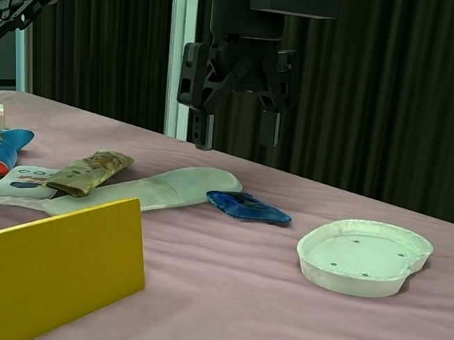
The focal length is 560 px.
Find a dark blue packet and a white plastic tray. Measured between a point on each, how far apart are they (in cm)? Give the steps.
Dark blue packet: pixel (246, 205), depth: about 65.8 cm
White plastic tray: pixel (349, 263), depth: about 53.5 cm
Difference across the image: about 10.8 cm
Depth difference = 65.8 - 53.5 = 12.3 cm
Total distance = sqrt(difference across the image^2 + depth difference^2) = sqrt(10.8^2 + 12.3^2) = 16.4 cm
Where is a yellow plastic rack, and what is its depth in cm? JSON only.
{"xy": [86, 276], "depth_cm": 40.7}
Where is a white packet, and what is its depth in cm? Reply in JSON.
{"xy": [18, 186], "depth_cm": 65.2}
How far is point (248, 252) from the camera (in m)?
0.56
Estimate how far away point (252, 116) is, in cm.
123.8
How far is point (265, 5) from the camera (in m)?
0.48
